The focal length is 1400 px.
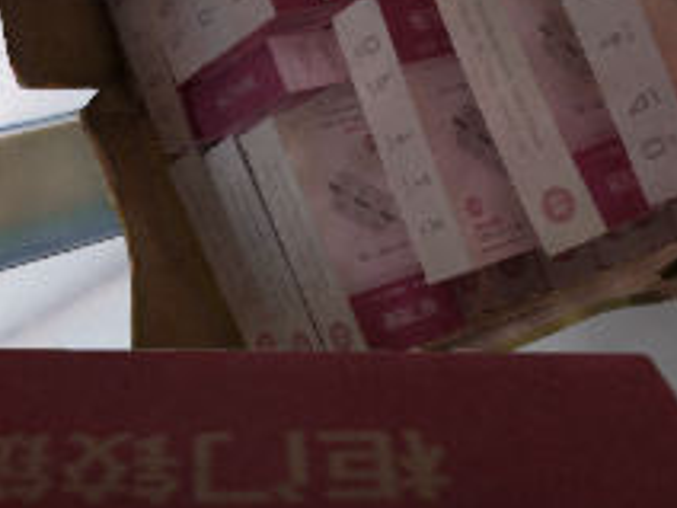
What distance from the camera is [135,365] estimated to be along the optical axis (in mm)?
90

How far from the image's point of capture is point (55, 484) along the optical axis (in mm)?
78

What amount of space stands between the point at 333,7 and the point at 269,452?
60.0 centimetres

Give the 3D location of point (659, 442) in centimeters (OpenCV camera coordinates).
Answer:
(1.9, 1.1, 8.5)

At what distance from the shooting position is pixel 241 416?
0.280 feet

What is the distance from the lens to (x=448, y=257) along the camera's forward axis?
0.600 m

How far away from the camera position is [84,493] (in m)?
0.078

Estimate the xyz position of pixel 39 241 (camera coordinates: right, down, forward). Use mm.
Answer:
(-201, -9, 928)

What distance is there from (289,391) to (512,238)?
20.79 inches

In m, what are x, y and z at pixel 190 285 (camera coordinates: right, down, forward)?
(-0.076, 0.016, 0.710)

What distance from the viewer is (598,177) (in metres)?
0.555

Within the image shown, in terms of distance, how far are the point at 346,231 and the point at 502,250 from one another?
0.083 metres

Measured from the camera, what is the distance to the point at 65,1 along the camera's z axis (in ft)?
2.277

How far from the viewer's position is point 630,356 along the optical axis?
9.5 cm

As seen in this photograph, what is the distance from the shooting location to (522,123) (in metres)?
0.558
